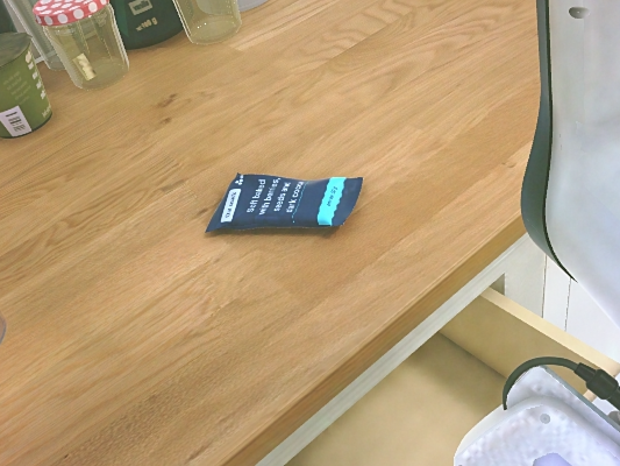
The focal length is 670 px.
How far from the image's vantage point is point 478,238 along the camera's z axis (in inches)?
18.84

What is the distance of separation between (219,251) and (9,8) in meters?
0.509

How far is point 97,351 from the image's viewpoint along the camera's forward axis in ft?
1.531

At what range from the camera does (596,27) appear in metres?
0.242

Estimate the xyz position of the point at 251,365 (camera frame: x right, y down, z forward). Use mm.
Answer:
(-38, 85, 432)

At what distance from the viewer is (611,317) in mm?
287

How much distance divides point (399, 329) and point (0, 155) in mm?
480

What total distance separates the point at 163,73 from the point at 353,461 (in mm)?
470

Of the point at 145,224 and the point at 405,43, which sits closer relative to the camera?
the point at 145,224

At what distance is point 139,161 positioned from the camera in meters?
0.638

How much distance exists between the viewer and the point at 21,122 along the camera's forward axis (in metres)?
0.707

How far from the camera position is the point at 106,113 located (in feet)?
2.367

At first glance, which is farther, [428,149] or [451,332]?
[451,332]

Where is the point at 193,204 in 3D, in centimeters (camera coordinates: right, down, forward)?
(-10.0, -2.4, 57.1)

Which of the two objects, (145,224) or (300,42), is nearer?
(145,224)

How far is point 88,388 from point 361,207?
9.42 inches

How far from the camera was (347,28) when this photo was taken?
0.760 metres
